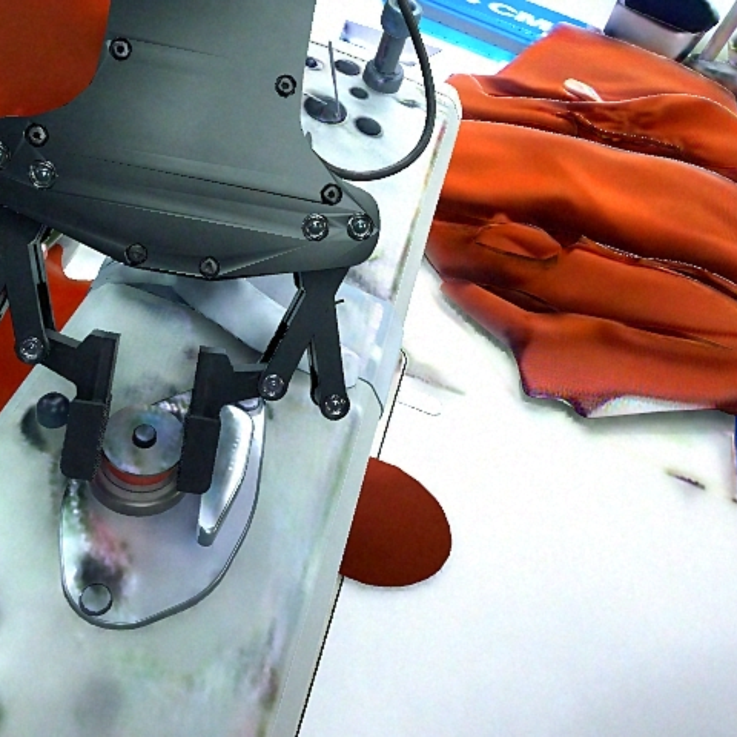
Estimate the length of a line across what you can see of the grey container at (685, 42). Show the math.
True size: about 9.3 cm
Edge pixels: (609, 15), (693, 48)
Size in the image = sqrt((693 - 609)^2 + (48 - 15)^2) = 90 px
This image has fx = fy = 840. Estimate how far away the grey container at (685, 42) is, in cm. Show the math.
Distance = focal length * true size / size in the image = 840 * 9.3 / 90 = 86.8 cm
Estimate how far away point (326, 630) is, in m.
0.443
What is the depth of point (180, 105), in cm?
18.3
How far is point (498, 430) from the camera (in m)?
0.551
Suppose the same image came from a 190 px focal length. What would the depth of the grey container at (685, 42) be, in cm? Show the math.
Distance = focal length * true size / size in the image = 190 * 9.3 / 90 = 19.6 cm
